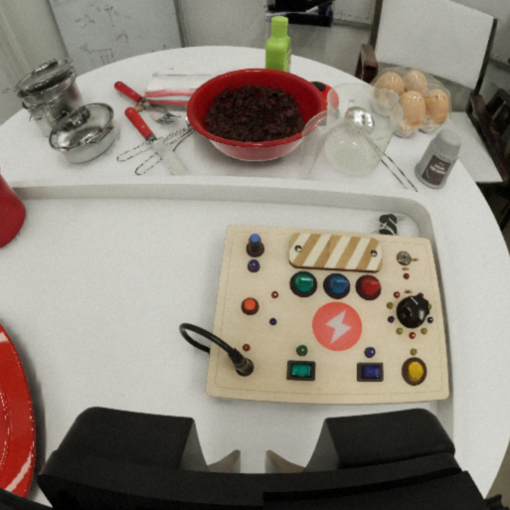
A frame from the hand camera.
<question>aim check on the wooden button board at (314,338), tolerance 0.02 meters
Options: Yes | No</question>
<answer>No</answer>
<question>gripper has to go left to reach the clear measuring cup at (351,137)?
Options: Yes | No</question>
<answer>No</answer>
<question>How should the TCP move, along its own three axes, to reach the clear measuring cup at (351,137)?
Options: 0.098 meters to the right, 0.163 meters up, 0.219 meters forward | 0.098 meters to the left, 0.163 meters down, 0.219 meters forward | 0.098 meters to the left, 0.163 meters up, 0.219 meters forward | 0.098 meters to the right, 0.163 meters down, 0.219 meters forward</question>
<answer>0.098 meters to the right, 0.163 meters up, 0.219 meters forward</answer>
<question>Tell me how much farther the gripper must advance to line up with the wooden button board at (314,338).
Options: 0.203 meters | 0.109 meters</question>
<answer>0.109 meters</answer>
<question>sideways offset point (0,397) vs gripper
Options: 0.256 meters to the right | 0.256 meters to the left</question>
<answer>0.256 meters to the left</answer>
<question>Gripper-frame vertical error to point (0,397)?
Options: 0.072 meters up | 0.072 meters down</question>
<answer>0.072 meters down</answer>
